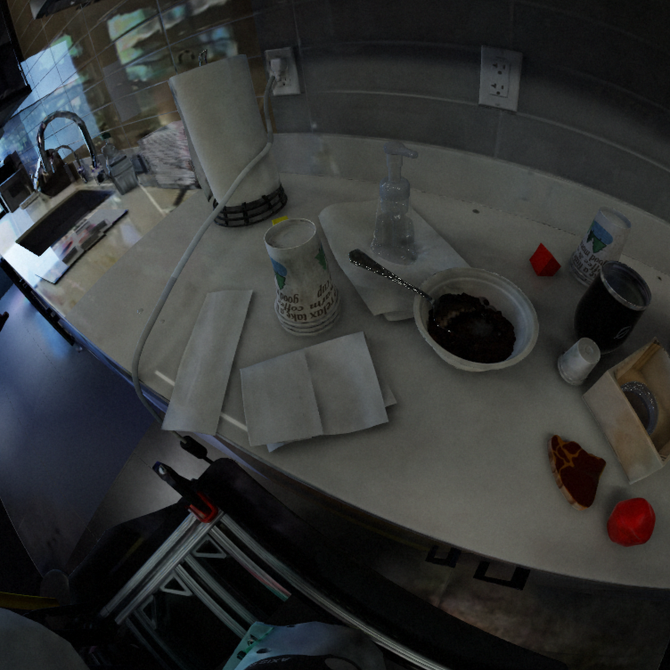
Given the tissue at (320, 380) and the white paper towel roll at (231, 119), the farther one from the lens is the white paper towel roll.
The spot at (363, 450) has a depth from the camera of 33.4 centimeters.
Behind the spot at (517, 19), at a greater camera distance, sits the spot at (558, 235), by 23.2 centimeters.
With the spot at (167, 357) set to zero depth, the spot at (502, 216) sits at 12.3 centimeters.
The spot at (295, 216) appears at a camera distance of 61.6 centimeters.
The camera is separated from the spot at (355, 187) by 66.6 centimeters.
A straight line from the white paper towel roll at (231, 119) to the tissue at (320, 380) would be 45.4 centimeters long.
